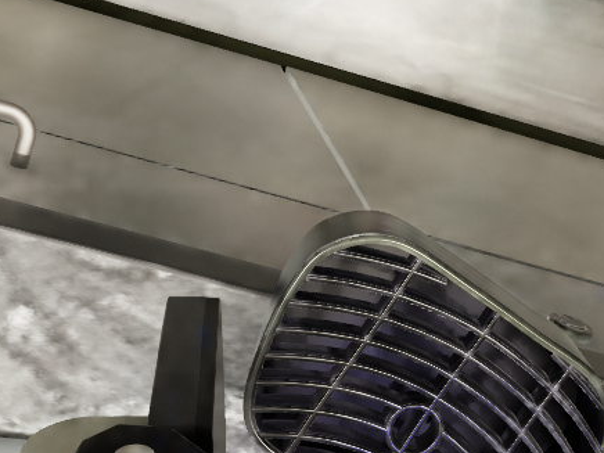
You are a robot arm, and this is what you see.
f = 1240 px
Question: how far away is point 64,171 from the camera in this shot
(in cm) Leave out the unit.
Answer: 59.7

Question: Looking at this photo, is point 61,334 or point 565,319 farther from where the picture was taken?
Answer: point 565,319

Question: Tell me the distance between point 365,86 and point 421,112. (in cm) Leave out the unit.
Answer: 7.7

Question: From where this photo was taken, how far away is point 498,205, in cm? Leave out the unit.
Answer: 85.8

